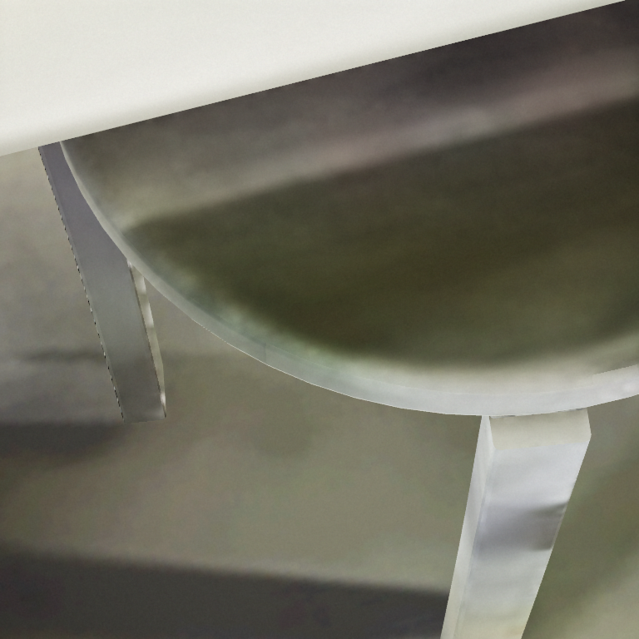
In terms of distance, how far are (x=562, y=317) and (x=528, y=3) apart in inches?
8.26

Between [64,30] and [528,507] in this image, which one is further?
[528,507]

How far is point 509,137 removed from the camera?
31.08 inches

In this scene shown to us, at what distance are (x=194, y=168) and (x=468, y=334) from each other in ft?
0.414

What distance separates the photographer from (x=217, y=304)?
759 millimetres

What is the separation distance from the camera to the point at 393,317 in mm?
757

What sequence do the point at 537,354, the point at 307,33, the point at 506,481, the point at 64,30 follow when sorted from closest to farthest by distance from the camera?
the point at 64,30, the point at 307,33, the point at 537,354, the point at 506,481

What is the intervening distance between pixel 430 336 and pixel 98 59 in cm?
25.3

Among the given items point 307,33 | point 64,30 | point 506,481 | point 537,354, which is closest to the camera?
point 64,30

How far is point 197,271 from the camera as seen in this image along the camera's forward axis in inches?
30.02

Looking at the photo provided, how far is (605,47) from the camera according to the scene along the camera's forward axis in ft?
2.650

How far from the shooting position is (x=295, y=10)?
1.775 feet

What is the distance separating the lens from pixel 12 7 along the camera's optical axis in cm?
50.2

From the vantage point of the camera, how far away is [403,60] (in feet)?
2.632

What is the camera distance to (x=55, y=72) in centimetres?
53.6

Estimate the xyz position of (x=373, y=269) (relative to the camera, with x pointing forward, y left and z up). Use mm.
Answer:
(764, -21, 19)

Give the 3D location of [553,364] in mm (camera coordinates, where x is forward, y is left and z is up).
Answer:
(752, -89, -17)

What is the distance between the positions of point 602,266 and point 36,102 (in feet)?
0.961

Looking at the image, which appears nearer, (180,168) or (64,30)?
(64,30)

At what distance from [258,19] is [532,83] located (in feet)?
0.917

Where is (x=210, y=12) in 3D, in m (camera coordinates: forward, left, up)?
(0.530, 0.029, 0.082)

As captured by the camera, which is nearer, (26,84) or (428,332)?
(26,84)

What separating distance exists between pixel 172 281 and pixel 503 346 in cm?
12.9
